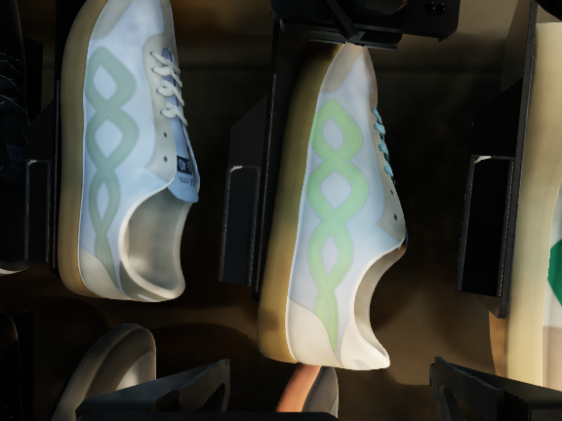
the white sneaker at <340, 222> z-depth (mm):
263
farther from viewpoint the spot at pixel <489, 412> vs the spot at pixel <502, 364>:
spot at pixel <502, 364>
further back: the shelf at <489, 236> or the spot at pixel <425, 51>:
spot at pixel <425, 51>
Euclidean distance the white sneaker at <340, 222> to the shelf at <489, 236> (mm):
87
